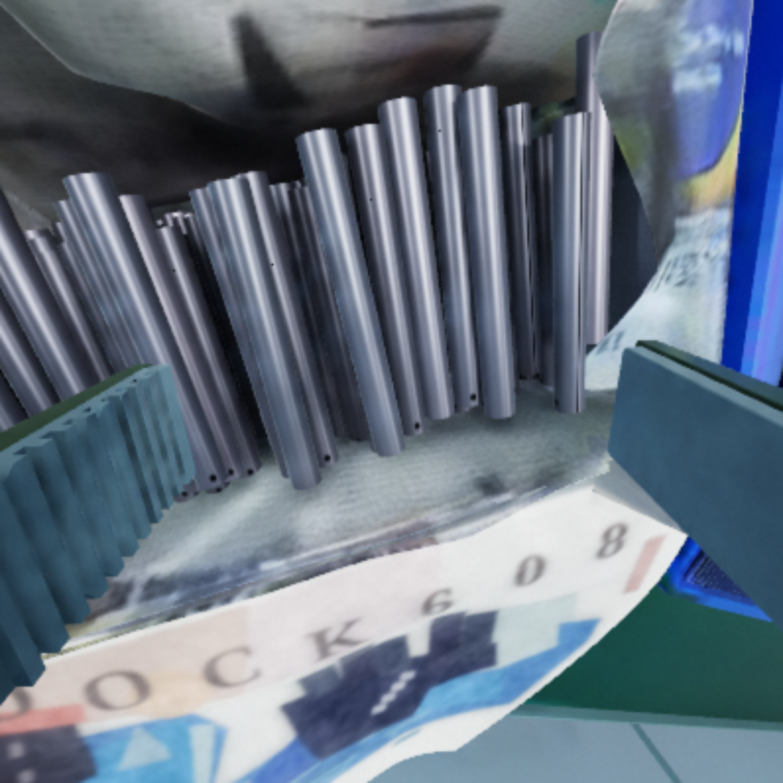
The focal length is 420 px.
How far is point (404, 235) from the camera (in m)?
0.184
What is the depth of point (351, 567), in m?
0.180
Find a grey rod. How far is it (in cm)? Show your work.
Position in the image: (473, 120)
Opposite edges: (476, 88), (496, 418)
Size in the image = √((496 - 476)² + (418 - 88)²) = 331 px
True size ≈ 13.9 cm
Distance from the camera = focal length · true size / size in the image = 420 · 13.9 / 331 = 17.6 cm
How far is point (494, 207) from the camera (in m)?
0.175
